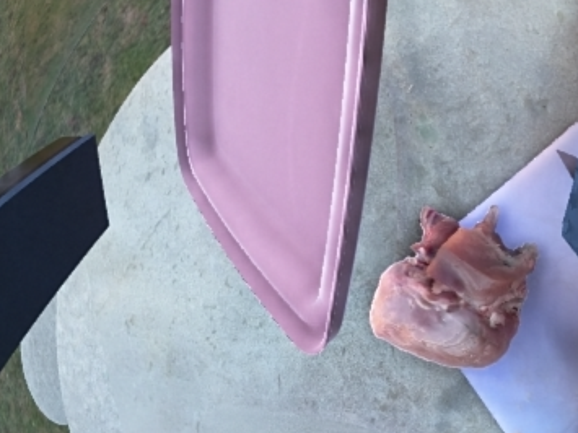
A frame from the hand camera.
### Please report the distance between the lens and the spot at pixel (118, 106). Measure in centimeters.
approx. 143.7 cm

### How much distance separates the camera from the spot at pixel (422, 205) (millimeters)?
approx. 371 mm

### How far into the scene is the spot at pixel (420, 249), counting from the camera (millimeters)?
approx. 342 mm

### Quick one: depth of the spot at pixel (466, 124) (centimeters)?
approx. 35.8 cm

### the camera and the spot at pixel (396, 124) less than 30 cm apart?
no

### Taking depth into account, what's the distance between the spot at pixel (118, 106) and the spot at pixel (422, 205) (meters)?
approx. 1.278 m

